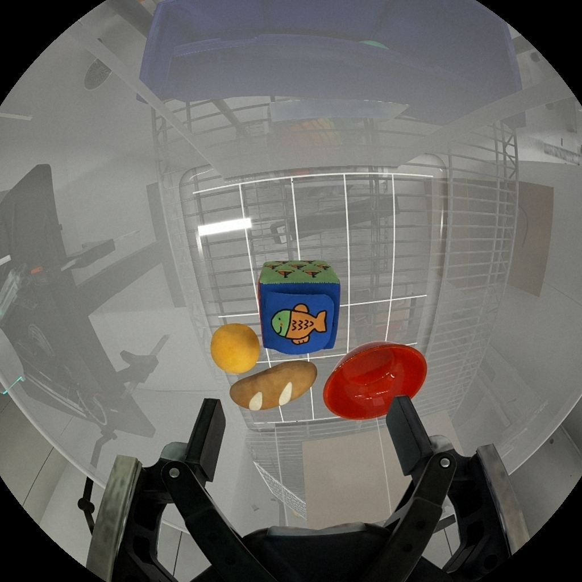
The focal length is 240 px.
Horizontally, the yellow ball seen at (243,342) is offset from the gripper to the left.
Right now, the colourful toy cube seen at (309,290) is 11 cm from the gripper tips.
The sideways correction needed to align the end effector with the brown oval toy seen at (273,389) is 3 cm left.
Along the tool axis, the red bowl seen at (354,385) sits beyond the tool tip by 19 cm.
The Euclidean distance from the gripper fingertips to point (343,395) is 27 cm.
